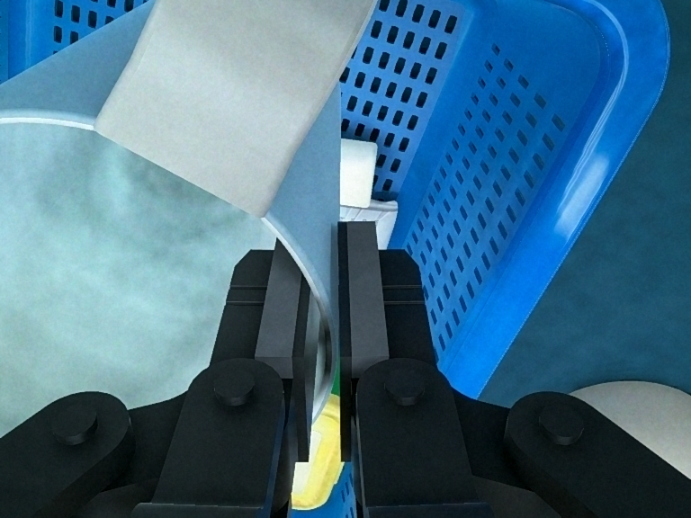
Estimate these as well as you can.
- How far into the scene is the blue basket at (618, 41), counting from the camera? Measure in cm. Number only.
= 19.6
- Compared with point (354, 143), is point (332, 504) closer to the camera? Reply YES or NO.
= NO
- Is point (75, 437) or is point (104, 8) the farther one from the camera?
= point (104, 8)
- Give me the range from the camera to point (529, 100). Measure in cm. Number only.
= 24.8
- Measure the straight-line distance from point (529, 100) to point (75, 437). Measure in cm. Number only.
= 21.0
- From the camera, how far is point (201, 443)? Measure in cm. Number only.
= 7.9
